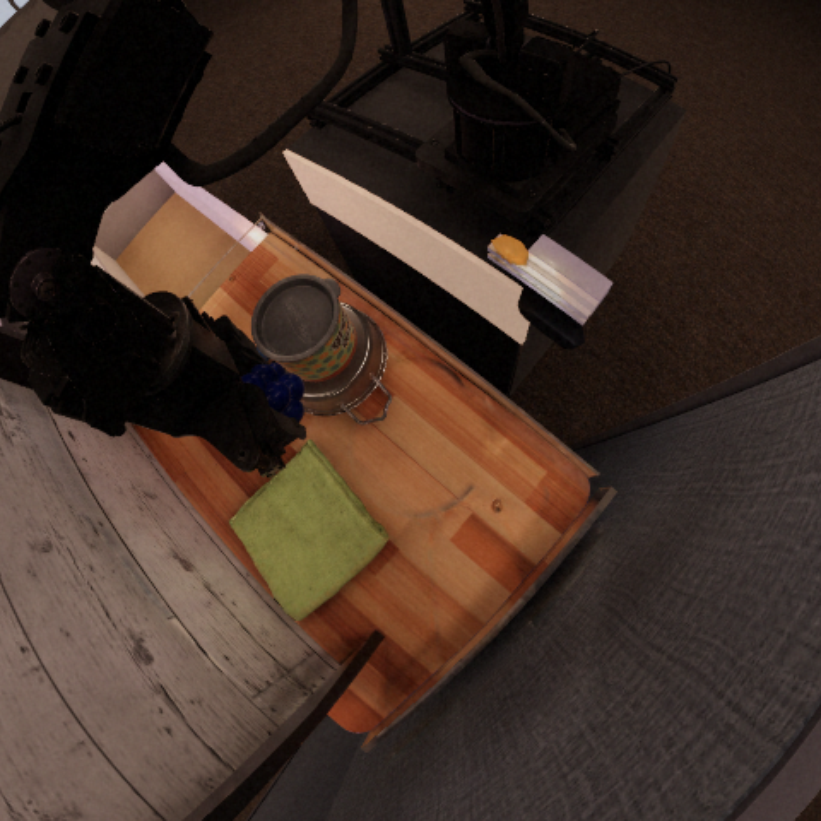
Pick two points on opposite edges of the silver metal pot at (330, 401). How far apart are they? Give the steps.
True span ≈ 8.2 cm
Edges: (336, 415), (377, 325)
Span in pixels = √((377 - 336)² + (415 - 325)²) = 99 px
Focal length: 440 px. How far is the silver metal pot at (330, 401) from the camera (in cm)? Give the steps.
Depth = focal length × true span / span in pixels = 440 × 8.2 / 99 = 36.4 cm
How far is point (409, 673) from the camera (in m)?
0.304
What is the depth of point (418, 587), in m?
0.318
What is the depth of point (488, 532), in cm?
31.9
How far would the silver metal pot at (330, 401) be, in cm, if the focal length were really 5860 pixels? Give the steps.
Depth = focal length × true span / span in pixels = 5860 × 8.2 / 99 = 485.4 cm
